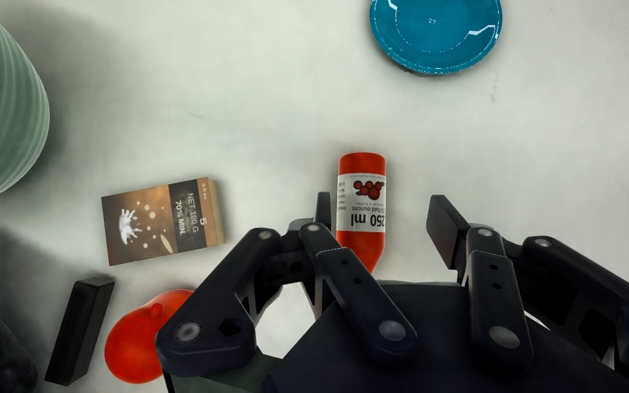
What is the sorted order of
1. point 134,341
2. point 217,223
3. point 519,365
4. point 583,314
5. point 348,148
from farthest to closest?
point 348,148 > point 217,223 > point 134,341 > point 583,314 > point 519,365

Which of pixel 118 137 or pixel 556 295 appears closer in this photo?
pixel 556 295

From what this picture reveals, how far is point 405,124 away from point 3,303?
32.6 cm

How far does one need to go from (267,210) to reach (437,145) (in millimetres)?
139

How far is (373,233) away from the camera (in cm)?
19.9

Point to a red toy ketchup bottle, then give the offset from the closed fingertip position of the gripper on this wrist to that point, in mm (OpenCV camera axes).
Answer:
[368, 242], offset (0, 24, 28)

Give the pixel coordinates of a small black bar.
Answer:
(75, 357)

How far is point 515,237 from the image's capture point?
23.0cm

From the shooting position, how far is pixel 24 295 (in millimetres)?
226

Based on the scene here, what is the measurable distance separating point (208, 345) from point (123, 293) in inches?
7.70

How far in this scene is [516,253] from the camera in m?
0.12

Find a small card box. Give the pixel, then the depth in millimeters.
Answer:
[158, 220], 211 millimeters

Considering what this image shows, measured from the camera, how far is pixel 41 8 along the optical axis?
24.7 centimetres

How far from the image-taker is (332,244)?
0.11m

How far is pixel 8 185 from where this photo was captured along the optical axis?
0.670 ft

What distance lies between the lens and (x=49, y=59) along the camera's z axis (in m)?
0.24

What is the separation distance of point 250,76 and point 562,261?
0.23 m

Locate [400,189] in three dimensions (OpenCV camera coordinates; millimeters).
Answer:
(65, -5, 233)

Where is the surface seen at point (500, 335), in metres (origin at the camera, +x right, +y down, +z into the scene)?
(0.042, 0.031, 0.069)

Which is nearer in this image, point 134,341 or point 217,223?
point 134,341
